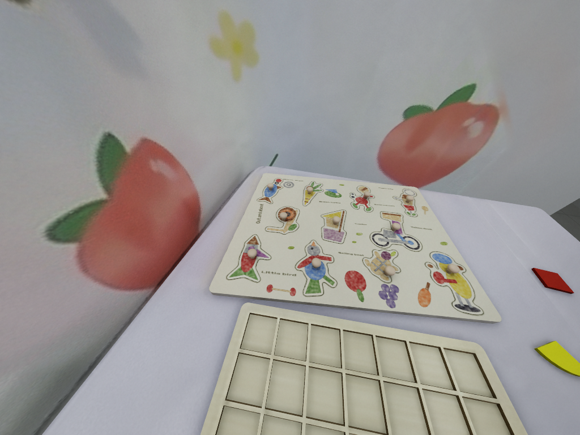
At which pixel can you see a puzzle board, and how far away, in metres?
(422, 295), 0.177 metres

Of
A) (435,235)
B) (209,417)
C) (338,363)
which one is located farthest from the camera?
(435,235)

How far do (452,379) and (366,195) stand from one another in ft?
0.707

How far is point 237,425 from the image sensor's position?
0.369 feet

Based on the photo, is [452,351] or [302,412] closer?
[302,412]

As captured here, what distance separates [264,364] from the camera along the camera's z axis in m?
0.134

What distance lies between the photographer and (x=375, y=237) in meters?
0.228

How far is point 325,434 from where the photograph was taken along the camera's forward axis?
11.2 centimetres

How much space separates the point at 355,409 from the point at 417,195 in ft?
1.001

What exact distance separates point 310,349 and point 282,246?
0.105m

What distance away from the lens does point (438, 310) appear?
6.60 inches

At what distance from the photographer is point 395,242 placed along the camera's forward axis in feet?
0.735

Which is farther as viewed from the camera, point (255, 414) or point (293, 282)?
point (293, 282)

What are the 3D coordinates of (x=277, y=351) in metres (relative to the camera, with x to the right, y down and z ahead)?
(-0.010, 0.110, 0.140)

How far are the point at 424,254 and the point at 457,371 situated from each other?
0.373 feet

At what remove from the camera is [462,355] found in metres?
0.144

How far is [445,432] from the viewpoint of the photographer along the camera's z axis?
4.52 inches

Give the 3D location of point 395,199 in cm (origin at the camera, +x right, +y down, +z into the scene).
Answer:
(17.7, -3.0, 28.7)
